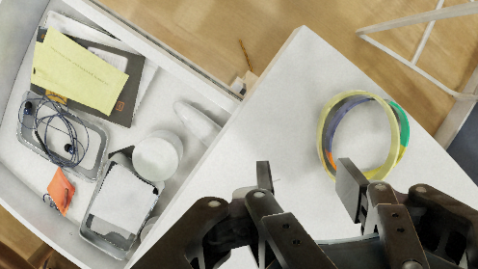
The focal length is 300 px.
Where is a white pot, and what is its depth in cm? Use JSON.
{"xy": [167, 148], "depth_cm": 31.7}
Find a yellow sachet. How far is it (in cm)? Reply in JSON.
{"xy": [44, 80], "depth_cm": 32.3}
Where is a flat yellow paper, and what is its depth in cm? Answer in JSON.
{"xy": [66, 54], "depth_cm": 31.0}
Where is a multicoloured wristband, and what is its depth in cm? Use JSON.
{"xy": [347, 108], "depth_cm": 19.5}
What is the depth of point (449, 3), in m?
0.887
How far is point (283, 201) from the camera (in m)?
0.223
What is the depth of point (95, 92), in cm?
32.6
